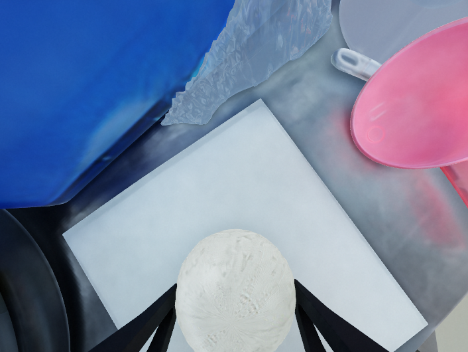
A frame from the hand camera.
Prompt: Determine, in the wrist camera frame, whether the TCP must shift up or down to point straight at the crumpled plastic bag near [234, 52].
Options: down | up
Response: up

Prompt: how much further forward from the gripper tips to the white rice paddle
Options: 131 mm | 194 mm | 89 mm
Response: 89 mm

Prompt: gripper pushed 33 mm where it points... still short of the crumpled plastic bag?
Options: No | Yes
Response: Yes

